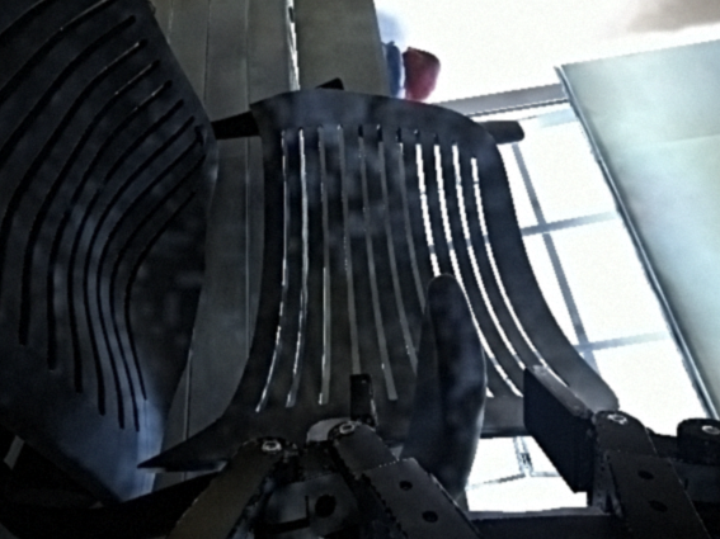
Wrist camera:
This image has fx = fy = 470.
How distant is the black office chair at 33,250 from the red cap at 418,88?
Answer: Approximately 1.08 metres.
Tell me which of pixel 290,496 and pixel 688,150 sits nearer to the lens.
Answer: Pixel 290,496.
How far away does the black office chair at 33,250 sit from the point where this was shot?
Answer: Approximately 0.33 metres.
